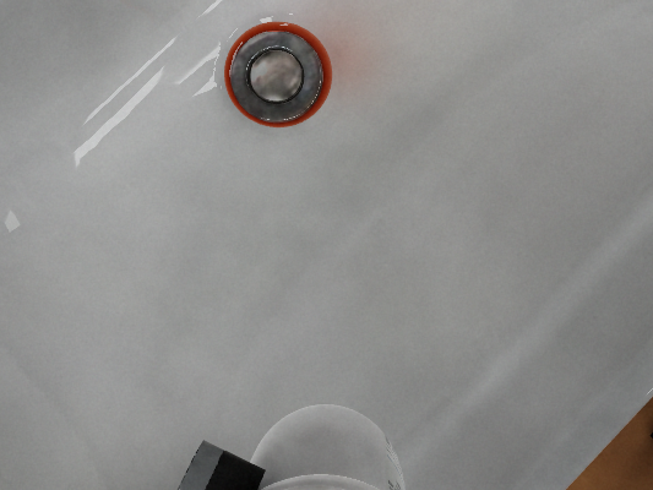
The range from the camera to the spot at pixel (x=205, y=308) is 18.3 inches.
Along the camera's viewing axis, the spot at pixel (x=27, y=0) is 15.4 inches out.
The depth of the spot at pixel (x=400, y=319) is 16.3 inches.
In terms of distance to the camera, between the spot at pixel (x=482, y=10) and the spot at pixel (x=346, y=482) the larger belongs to the spot at pixel (x=482, y=10).
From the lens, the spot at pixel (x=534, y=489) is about 12.7 inches away.
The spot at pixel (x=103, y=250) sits 18.3 inches from the camera.
